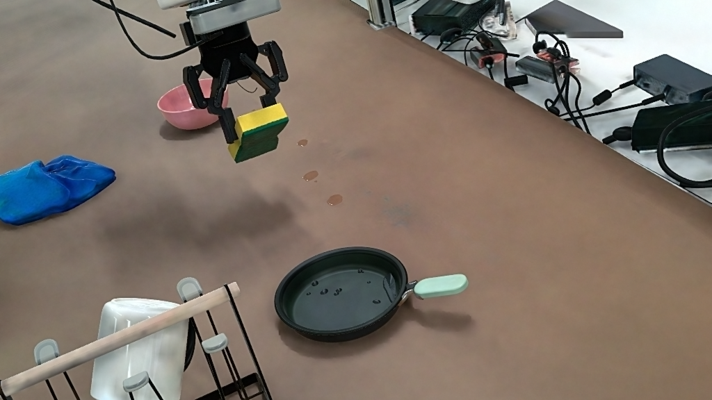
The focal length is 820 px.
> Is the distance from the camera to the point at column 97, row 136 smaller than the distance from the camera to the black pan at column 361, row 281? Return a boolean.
false
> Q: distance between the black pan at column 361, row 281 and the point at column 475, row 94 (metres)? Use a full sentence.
From the black pan at column 361, row 281 to the point at column 475, row 94 it is 0.52 m.
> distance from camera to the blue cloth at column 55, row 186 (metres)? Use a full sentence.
From the lens, the blue cloth at column 55, row 186 is about 1.36 m away.
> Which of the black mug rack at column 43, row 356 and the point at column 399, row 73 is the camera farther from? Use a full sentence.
Measured from the camera, the farther of the black mug rack at column 43, row 356 and the point at column 399, row 73 is the point at column 399, row 73.
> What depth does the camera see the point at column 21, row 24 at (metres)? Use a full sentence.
Along the camera's viewing axis, the point at column 21, row 24 is 2.36 m out.
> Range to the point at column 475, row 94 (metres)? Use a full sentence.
Seen from the camera, the point at column 475, row 94 lies at a depth of 1.42 m.
